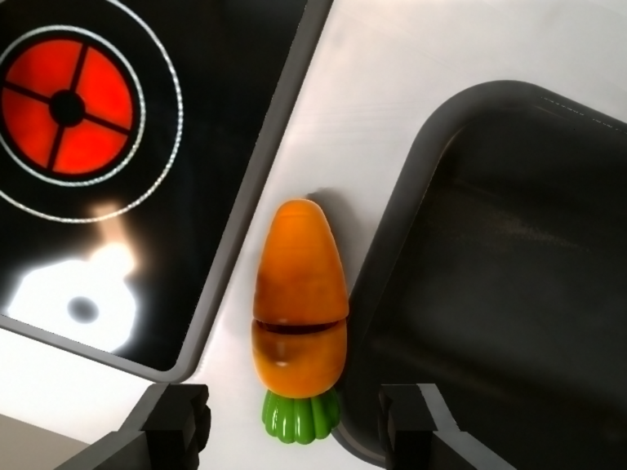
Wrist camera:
i need the depth for the carrot at 302,288 10.8cm
i need the depth for the spot at 135,408 7.9cm
i need the depth for the spot at 492,245 20.4cm
i need the depth for the spot at 153,127 13.0cm
i need the depth for the spot at 92,290 13.8cm
i need the depth for the spot at 360,422 15.2cm
